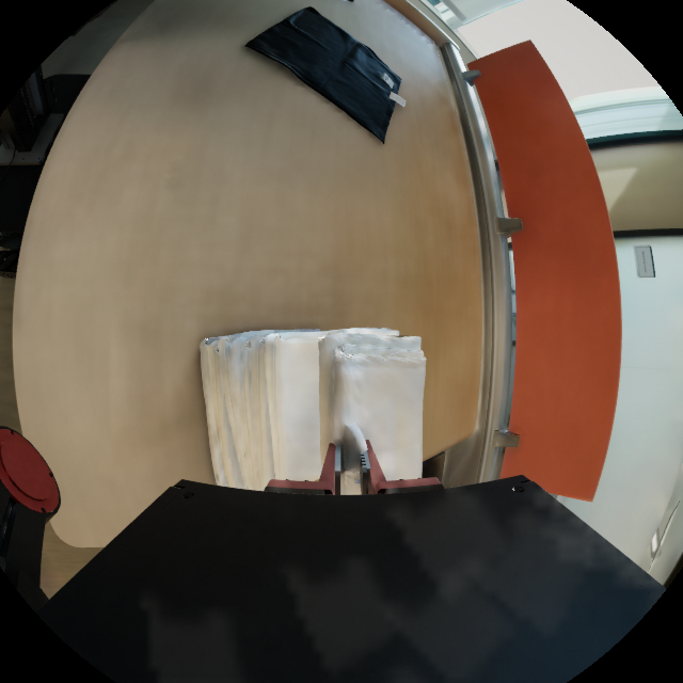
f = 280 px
fingertip distance (the folded white towel at [243, 400]) ... 0.14 metres
